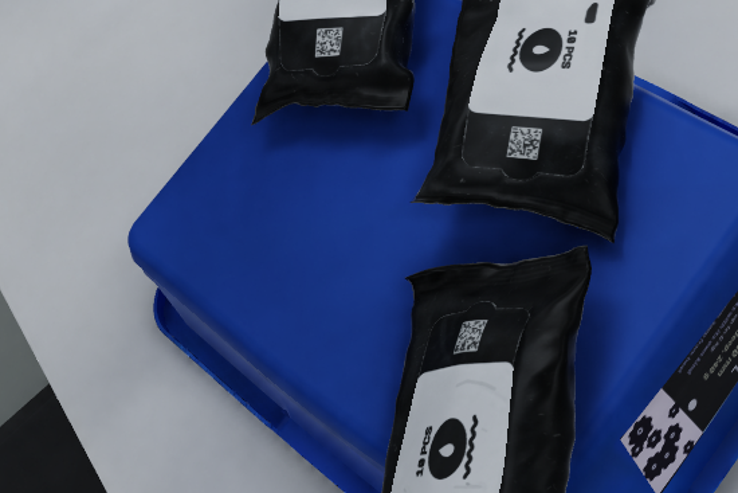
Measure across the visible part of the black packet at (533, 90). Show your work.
Real size ≈ 8.2 cm
Edge pixels: (449, 74), (630, 110)
Size in the image = √((630 - 449)² + (110 - 74)²) = 185 px
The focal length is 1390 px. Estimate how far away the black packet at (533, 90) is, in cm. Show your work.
Depth = focal length · real size / size in the image = 1390 · 8.2 / 185 = 61.6 cm
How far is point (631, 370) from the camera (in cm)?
54.3
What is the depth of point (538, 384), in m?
0.517
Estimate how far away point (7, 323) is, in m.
1.837
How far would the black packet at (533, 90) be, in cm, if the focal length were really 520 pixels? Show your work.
Depth = focal length · real size / size in the image = 520 · 8.2 / 185 = 23.0 cm
